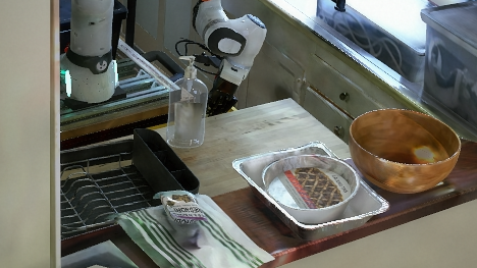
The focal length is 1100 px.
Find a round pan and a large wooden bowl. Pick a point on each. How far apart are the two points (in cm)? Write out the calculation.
Round pan: at (303, 190), depth ≈ 259.7 cm
Large wooden bowl: at (413, 159), depth ≈ 278.9 cm
Difference in the image plane ≈ 28.4 cm
Depth difference = 278.9 − 259.7 = 19.2 cm
Straight-line distance = √(difference in the image plane² + depth difference²) = √(28.4² + 19.2²) = 34.3 cm
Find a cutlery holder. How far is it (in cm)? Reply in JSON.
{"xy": [164, 176], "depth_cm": 266.6}
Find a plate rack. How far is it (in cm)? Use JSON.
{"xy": [96, 155], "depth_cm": 278.2}
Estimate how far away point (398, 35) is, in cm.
354.7
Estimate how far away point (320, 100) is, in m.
3.893
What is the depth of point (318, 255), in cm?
259.7
